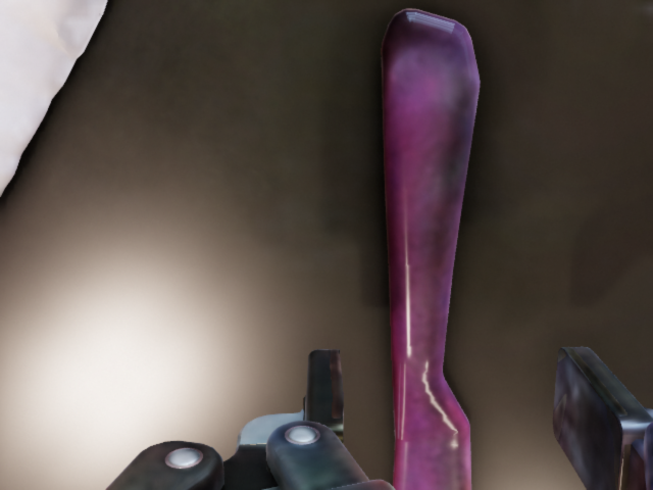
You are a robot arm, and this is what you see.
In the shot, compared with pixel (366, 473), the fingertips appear higher.
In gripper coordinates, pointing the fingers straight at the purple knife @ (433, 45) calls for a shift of 2 mm to the left and 74 mm up.
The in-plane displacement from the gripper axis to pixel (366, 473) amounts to 16 mm to the left and 43 mm down.
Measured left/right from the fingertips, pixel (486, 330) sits 16 mm to the right.
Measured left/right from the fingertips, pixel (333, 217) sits 25 mm to the left.
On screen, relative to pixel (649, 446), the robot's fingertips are higher.
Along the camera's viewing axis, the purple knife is 176 mm out.
